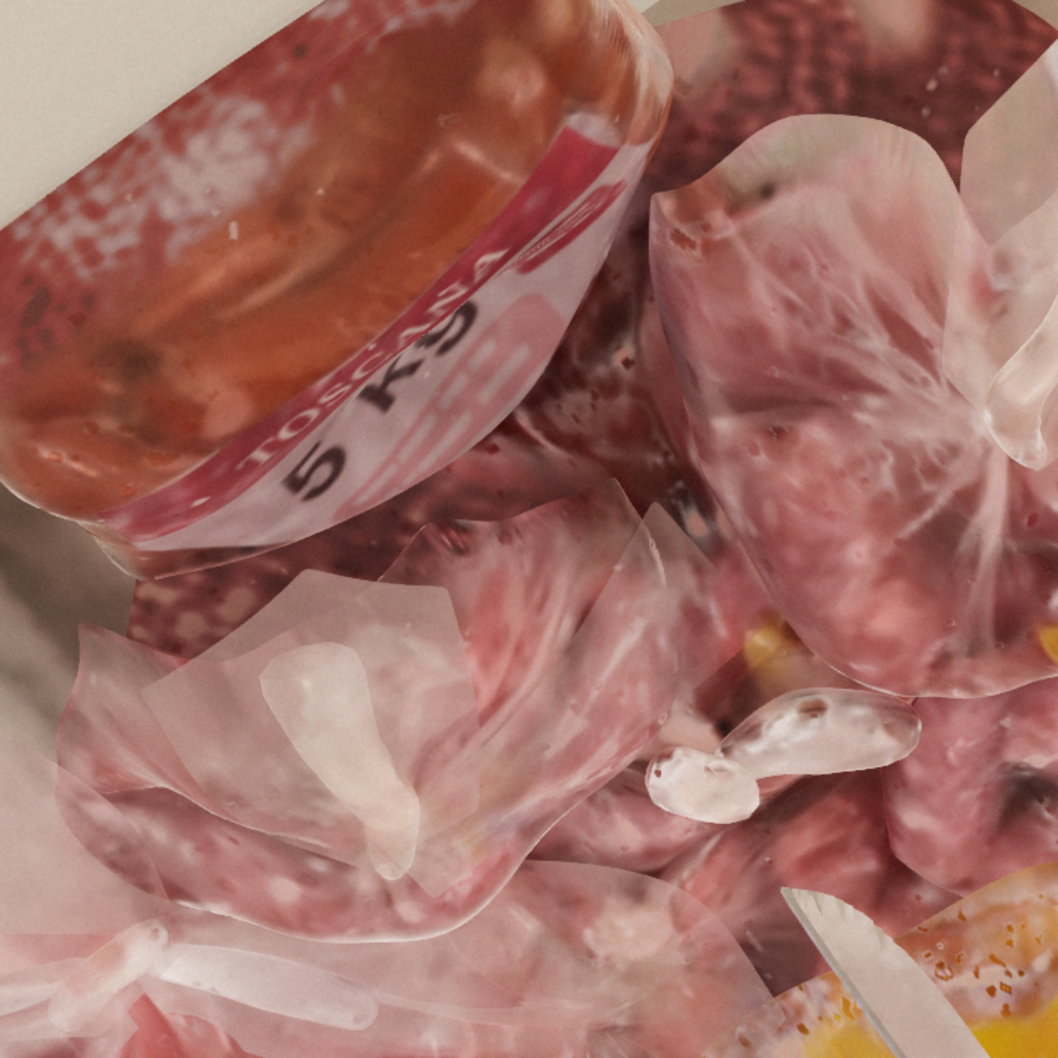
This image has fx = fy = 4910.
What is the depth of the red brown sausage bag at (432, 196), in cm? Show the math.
Real size ~ 22.6 cm
Edge pixels: (14, 494), (659, 36)
Size in the image = sqrt((659 - 14)**2 + (494 - 36)**2) = 791 px
Distance = focal length * real size / size in the image = 4910 * 22.6 / 791 = 140.3 cm
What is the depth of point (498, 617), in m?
1.435
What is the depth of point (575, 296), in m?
1.466
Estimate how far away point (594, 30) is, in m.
1.378
